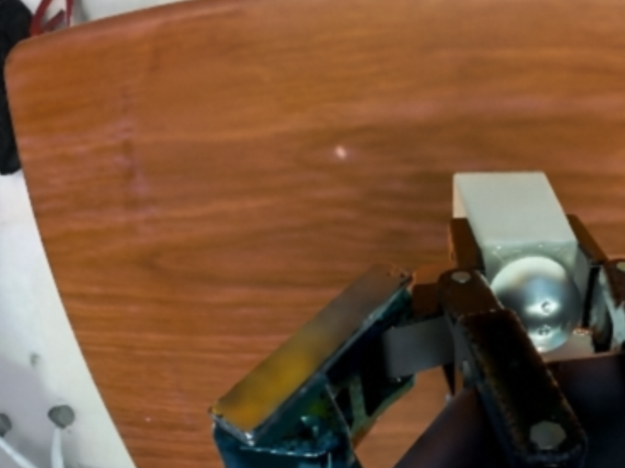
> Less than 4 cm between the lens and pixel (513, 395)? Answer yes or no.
No.
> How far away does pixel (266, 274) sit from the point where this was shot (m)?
0.27 m or so.
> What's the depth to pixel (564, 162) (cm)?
I'd say 22 cm.
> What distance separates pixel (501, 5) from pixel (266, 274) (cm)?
I get 18 cm.
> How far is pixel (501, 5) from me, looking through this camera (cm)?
Depth: 20 cm.
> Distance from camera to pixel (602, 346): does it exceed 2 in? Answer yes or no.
Yes.
